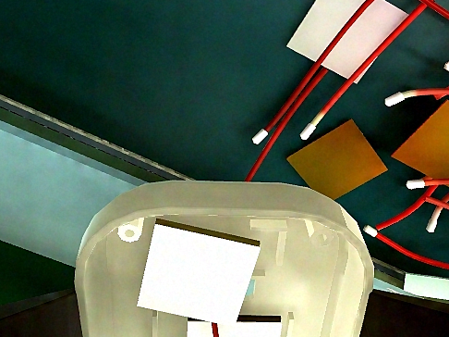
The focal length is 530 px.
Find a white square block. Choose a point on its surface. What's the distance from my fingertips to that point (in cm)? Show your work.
Where the fingertips would meet: at (219, 316), depth ≈ 11.3 cm
White square block: at (170, 285), depth ≈ 10.5 cm
Ahead = object depth - fingertip depth = 10.5 - 11.3 = -0.8 cm
Right of the fingertips ≈ -1.0 cm
Down from the fingertips ≈ -0.9 cm
Straight-line distance = √(ahead² + right² + down²) = √((-0.8)² + (-1.0)² + (-0.9)²) = 1.6 cm
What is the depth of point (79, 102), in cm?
14.3
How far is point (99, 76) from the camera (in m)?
0.139
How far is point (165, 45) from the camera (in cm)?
13.5
